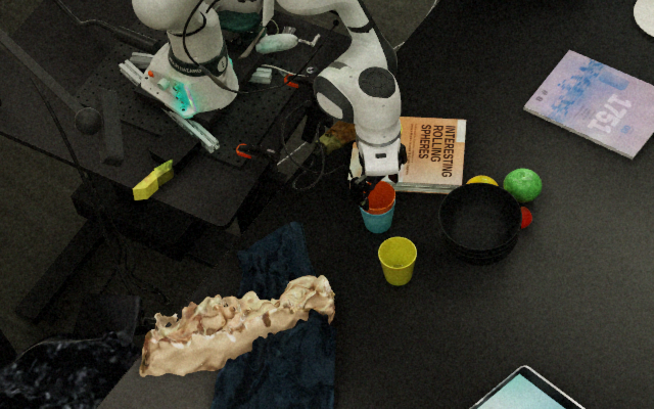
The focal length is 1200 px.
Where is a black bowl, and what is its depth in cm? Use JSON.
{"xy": [500, 216], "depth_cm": 250.2}
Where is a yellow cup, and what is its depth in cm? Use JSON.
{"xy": [393, 250], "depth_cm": 246.3}
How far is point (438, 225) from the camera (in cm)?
245.2
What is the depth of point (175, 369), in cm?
237.4
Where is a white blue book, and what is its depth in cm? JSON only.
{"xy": [604, 94], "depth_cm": 271.8}
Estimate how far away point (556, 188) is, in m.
2.59
